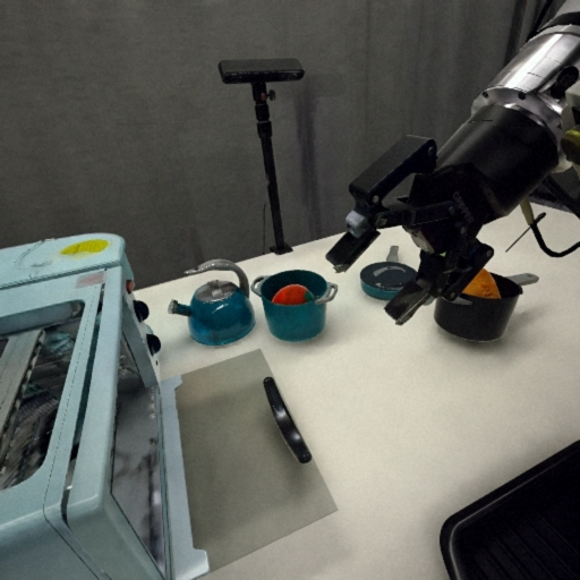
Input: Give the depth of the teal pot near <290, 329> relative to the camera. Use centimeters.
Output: 56.9
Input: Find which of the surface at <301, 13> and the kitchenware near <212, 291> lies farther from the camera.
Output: surface at <301, 13>
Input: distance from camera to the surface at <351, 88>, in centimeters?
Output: 130.9
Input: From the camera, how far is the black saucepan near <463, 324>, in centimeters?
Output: 52.3
